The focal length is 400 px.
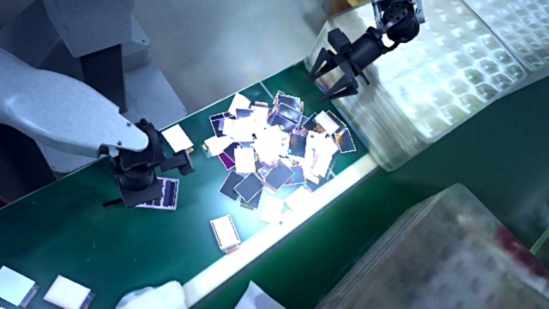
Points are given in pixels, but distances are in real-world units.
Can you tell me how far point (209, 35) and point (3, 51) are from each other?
1.531m

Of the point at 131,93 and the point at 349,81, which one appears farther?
the point at 131,93

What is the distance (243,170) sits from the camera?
917mm

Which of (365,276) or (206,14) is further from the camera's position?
(206,14)

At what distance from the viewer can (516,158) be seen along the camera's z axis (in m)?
1.217

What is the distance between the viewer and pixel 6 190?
144.9cm

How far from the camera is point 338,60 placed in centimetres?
81.3

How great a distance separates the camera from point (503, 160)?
1197mm

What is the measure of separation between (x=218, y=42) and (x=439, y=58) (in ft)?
4.054

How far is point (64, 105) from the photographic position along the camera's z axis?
54.2cm

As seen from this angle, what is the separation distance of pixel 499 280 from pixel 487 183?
41.4 centimetres

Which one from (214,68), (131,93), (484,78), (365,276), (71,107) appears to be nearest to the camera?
(71,107)

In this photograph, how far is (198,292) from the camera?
795 mm

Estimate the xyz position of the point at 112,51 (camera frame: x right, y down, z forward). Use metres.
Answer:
(-0.456, -0.291, 1.127)

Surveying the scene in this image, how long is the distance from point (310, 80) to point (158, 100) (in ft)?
2.683

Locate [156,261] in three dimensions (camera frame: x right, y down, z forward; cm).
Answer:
(-23.5, 21.3, 79.8)

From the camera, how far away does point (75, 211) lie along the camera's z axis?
0.793 m

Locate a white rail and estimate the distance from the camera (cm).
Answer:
(244, 252), 85.4 cm
